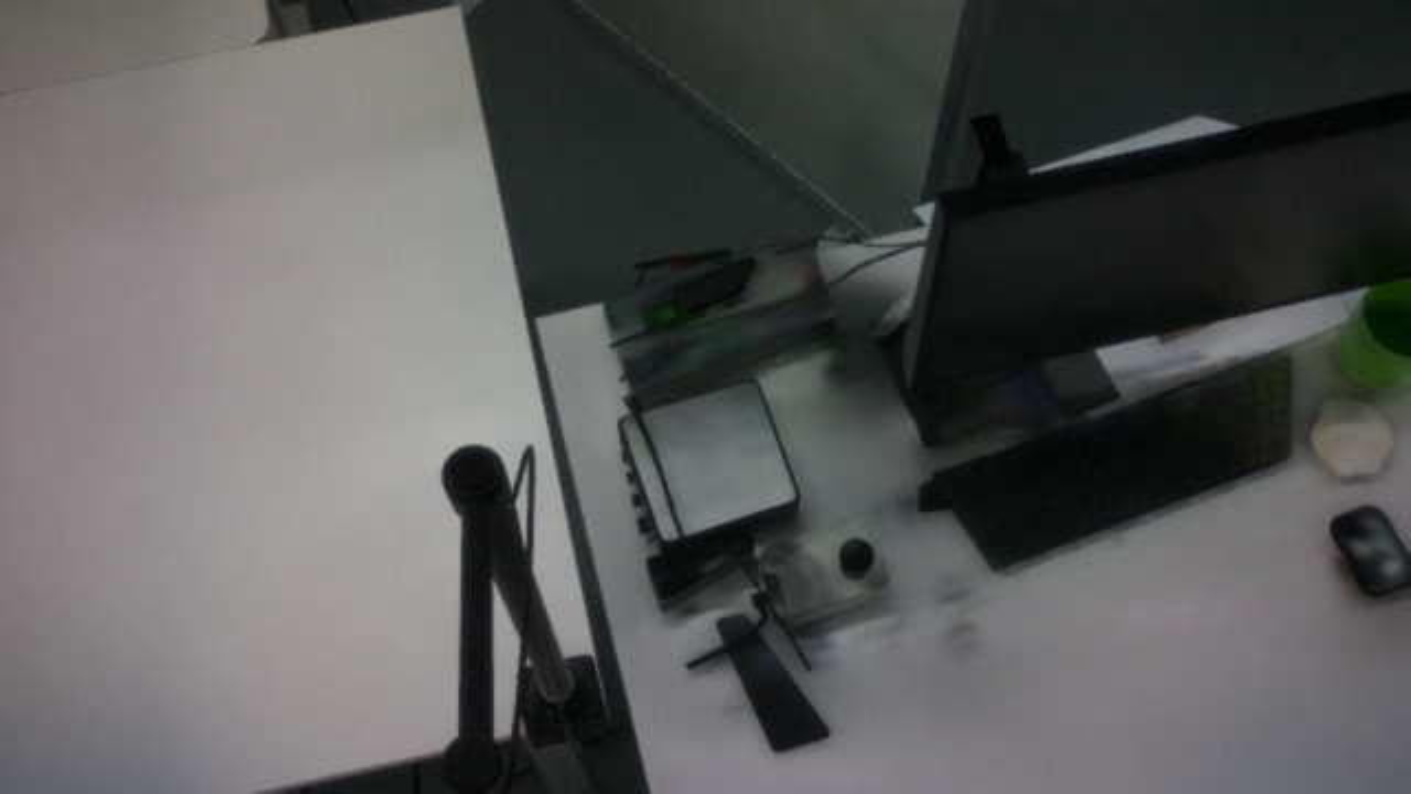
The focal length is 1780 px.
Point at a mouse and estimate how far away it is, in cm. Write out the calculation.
Location: (1390, 576)
Edge pixels: (1350, 509), (1396, 593)
Span in the image = √((1396 - 1350)² + (593 - 509)²) = 96 px
Actual span ≈ 9.2 cm
Distance = focal length × actual span / span in the image = 1780 × 9.2 / 96 = 170.6 cm
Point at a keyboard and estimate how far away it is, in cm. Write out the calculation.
Location: (1079, 499)
Edge pixels: (960, 524), (1291, 407)
Span in the image = √((1291 - 960)² + (524 - 407)²) = 351 px
Actual span ≈ 36.5 cm
Distance = focal length × actual span / span in the image = 1780 × 36.5 / 351 = 185.1 cm
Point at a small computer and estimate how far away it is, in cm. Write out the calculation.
Location: (719, 446)
Edge pixels: (628, 481), (782, 445)
Span in the image = √((782 - 628)² + (481 - 445)²) = 158 px
Actual span ≈ 15.8 cm
Distance = focal length × actual span / span in the image = 1780 × 15.8 / 158 = 178.0 cm
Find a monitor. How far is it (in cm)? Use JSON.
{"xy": [1180, 252], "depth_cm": 159.1}
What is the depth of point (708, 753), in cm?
171.2
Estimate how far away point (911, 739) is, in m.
1.717
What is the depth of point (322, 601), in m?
1.728
